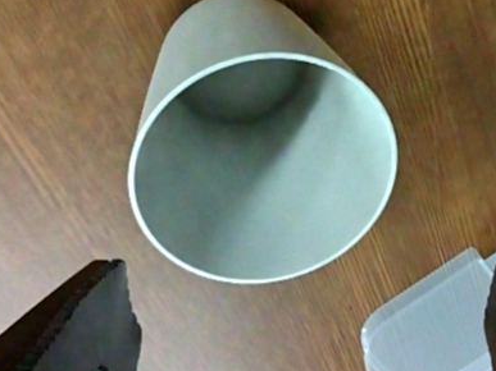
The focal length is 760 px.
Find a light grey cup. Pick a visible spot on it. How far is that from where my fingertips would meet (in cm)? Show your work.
Where the fingertips would meet: at (313, 293), depth ≈ 10.2 cm
Light grey cup: at (232, 106), depth ≈ 29.5 cm
Ahead = object depth − fingertip depth = 29.5 − 10.2 = 19.3 cm
Right of the fingertips ≈ -3.7 cm
Down from the fingertips ≈ -1.7 cm
Distance = √(ahead² + right² + down²) = √(19.3² + (-3.7)² + (-1.7)²) = 19.7 cm
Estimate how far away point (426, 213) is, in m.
0.34
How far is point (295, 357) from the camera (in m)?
0.36
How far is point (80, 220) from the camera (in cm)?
30.5
